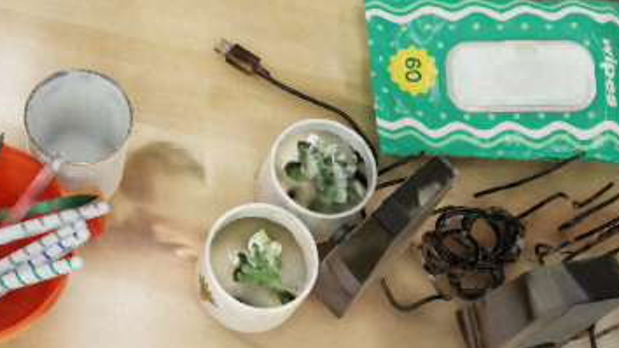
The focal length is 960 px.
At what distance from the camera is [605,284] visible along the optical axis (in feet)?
2.053

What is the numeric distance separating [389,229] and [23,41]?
1.167 feet

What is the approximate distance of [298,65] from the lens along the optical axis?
811 millimetres

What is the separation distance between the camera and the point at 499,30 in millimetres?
826

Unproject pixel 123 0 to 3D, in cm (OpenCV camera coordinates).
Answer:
(-15.7, -14.6, 79.6)

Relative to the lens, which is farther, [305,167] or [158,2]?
[158,2]

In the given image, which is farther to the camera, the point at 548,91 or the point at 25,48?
the point at 548,91

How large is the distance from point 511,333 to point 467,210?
0.461 feet

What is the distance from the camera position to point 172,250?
71.6 cm

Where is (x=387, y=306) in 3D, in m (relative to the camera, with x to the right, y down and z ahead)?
(0.058, 0.100, 0.741)

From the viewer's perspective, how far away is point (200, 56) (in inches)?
31.15

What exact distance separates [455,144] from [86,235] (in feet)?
1.078

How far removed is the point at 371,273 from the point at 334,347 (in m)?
0.097

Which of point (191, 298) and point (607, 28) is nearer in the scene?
point (191, 298)

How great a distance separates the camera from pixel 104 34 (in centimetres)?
77.8

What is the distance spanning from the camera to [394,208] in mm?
584

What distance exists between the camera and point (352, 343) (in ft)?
2.370

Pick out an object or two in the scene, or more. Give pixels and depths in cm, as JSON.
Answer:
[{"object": "white plant pot", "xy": [257, 264], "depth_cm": 67.8}, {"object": "black speaker", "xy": [359, 252], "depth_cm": 63.2}]
